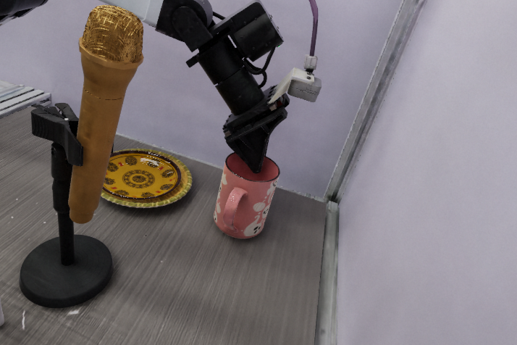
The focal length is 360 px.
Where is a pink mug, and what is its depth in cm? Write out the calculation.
Pixel: (238, 212)
Opposite edges: (218, 190), (271, 201)
Apparent size = √((271 - 218)² + (201 - 190)²) = 54 px
Real size ≈ 8.5 cm
Depth = focal length × real size / apparent size = 360 × 8.5 / 54 = 56.7 cm
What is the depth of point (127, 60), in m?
0.275
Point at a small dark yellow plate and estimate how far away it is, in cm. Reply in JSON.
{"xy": [127, 170], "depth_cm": 65.7}
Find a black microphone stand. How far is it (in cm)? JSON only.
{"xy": [54, 285], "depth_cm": 42.8}
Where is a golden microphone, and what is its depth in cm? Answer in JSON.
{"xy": [111, 58], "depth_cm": 26.8}
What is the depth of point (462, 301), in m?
0.235
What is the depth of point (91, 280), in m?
0.444
